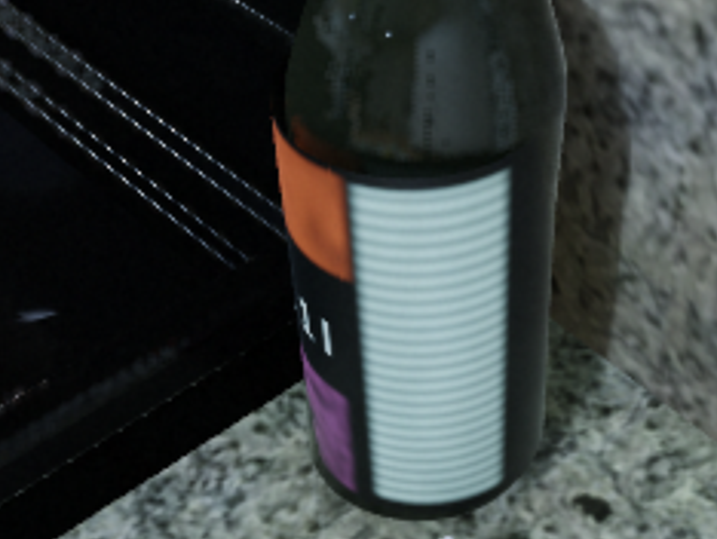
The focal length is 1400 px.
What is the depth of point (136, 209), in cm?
55.1
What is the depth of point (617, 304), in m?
0.527
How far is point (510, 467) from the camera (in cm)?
48.6
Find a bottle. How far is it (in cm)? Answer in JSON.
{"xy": [381, 176], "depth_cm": 39.0}
